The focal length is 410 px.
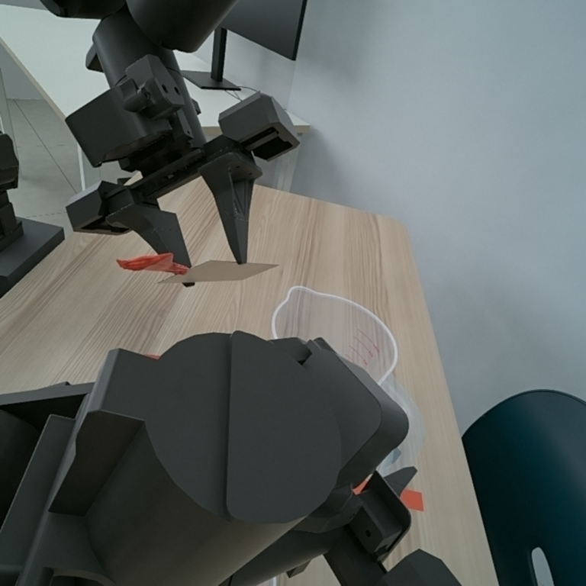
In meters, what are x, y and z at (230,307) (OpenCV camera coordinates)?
(-0.091, 0.022, 0.595)

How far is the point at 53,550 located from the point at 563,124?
3.318ft

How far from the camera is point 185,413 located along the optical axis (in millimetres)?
100

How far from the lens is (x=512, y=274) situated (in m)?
0.967

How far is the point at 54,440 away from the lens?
13.4cm

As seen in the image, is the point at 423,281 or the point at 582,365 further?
the point at 423,281

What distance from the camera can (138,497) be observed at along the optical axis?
3.78 inches

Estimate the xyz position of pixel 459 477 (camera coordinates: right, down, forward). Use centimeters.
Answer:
(18.6, 20.6, 45.8)

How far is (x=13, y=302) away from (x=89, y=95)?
2.690ft

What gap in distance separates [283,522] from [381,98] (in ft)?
3.978

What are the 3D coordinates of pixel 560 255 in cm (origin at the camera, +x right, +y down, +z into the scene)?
(57.2, -7.9, 87.8)

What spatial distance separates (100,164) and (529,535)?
611mm

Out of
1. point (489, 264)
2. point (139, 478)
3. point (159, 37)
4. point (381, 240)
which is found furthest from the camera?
point (489, 264)

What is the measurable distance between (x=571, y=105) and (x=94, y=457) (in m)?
0.999

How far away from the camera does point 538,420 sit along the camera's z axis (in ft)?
1.749

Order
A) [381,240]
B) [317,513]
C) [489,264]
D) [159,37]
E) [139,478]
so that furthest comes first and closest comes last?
[489,264], [381,240], [159,37], [317,513], [139,478]

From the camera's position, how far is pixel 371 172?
121.3cm

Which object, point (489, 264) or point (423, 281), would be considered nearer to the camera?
point (489, 264)

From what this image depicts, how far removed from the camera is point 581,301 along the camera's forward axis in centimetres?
86.8

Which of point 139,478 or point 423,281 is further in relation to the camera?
point 423,281

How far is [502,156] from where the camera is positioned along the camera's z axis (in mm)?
920

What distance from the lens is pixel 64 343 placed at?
48.5 centimetres

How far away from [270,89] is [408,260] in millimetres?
988
